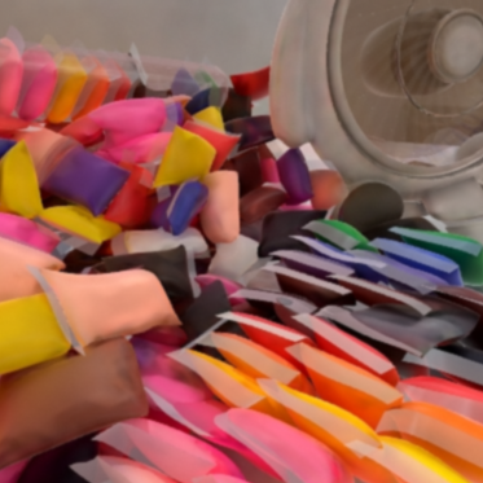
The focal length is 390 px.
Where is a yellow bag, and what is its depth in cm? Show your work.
Position in the image: (172, 150)
Edge pixels: (169, 184), (192, 133)
Span in pixels = sqrt((192 - 169)^2 + (184 - 133)^2) = 56 px
Actual span: about 4.3 cm
Distance from the camera = focal length * actual span / span in pixels = 390 * 4.3 / 56 = 29.9 cm
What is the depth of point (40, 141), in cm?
32.6
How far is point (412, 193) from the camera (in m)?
0.35
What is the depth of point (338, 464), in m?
0.15
